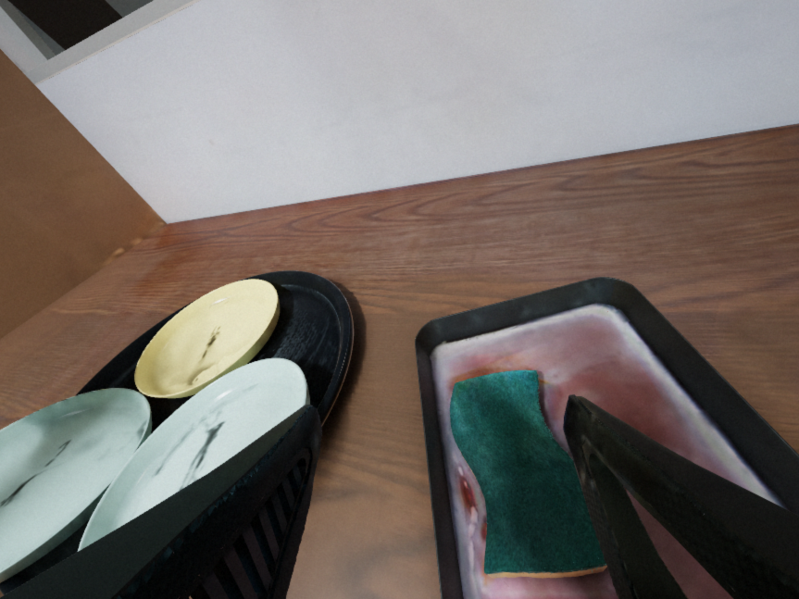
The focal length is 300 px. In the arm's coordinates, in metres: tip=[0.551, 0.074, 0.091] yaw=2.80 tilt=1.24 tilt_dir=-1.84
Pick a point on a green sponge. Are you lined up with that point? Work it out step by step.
Green sponge: pixel (545, 529)
Spot straight below the gripper: (488, 513)
Offset right in the picture ≈ 0.030 m
Offset up in the picture ≈ -0.010 m
Picture right, in the arm's axes = (cos(yaw), sin(yaw)) = (cos(2.80), sin(2.80)) = (-0.942, 0.335)
Picture up, in the arm's axes = (-sin(yaw), cos(yaw)) = (-0.335, -0.942)
Move = offset right * picture right + offset up * picture up = 0.030 * (-0.942, 0.335) + (-0.010) * (-0.335, -0.942) = (-0.025, 0.019) m
New position = tip + move = (0.551, 0.074) + (-0.025, 0.019) = (0.526, 0.093) m
Distance to move = sqrt((-0.025)^2 + 0.019^2) = 0.031 m
Lined up (within 0.02 m)? 0.031 >= 0.02, so no
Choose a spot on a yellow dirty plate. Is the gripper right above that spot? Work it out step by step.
Yellow dirty plate: pixel (167, 368)
Spot straight below the gripper: (488, 513)
Offset right in the picture ≈ -0.384 m
Offset up in the picture ≈ 0.176 m
Picture right, in the arm's axes = (cos(yaw), sin(yaw)) = (cos(2.80), sin(2.80)) = (-0.942, 0.335)
Picture up, in the arm's axes = (-sin(yaw), cos(yaw)) = (-0.335, -0.942)
Move = offset right * picture right + offset up * picture up = -0.384 * (-0.942, 0.335) + 0.176 * (-0.335, -0.942) = (0.303, -0.294) m
New position = tip + move = (0.551, 0.074) + (0.303, -0.294) = (0.854, -0.220) m
Distance to move = sqrt(0.303^2 + (-0.294)^2) = 0.422 m
Lined up (within 0.02 m)? 0.422 >= 0.02, so no
